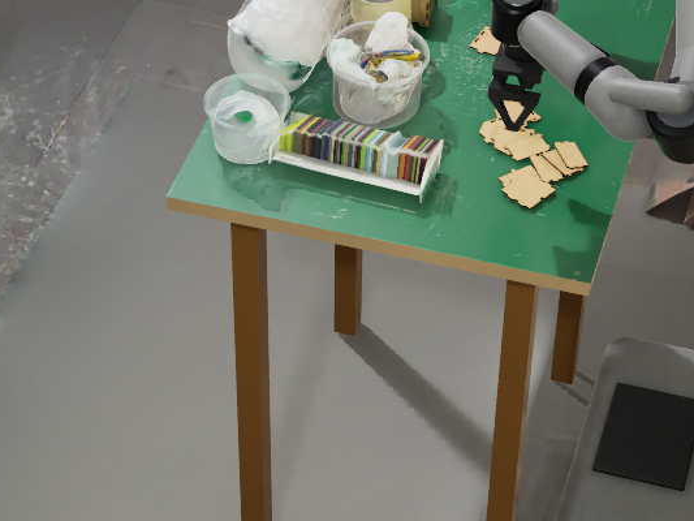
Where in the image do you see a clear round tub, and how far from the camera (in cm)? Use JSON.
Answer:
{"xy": [350, 104], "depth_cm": 303.5}

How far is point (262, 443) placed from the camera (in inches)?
133.94

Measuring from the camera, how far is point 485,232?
2.905m

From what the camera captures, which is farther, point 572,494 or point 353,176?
point 572,494

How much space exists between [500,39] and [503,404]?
69.0 cm

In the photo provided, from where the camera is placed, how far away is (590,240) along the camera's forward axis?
289.6 centimetres

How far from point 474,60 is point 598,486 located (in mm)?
742

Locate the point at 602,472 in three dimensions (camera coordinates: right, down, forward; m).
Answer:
(0.409, 0.339, 3.472)

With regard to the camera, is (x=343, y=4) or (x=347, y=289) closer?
(x=343, y=4)

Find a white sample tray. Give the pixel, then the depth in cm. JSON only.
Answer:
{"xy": [423, 186], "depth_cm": 293.3}

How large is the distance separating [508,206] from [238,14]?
0.473m

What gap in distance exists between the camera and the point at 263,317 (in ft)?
10.611

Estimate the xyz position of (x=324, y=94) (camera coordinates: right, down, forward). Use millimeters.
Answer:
(-32, -238, 3112)

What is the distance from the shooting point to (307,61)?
302.5 cm

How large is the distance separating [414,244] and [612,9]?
0.604m

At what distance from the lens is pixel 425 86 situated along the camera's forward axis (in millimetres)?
3128

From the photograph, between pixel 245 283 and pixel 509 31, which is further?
pixel 245 283

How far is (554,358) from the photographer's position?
384.4cm

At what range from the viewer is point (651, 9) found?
128.57 inches
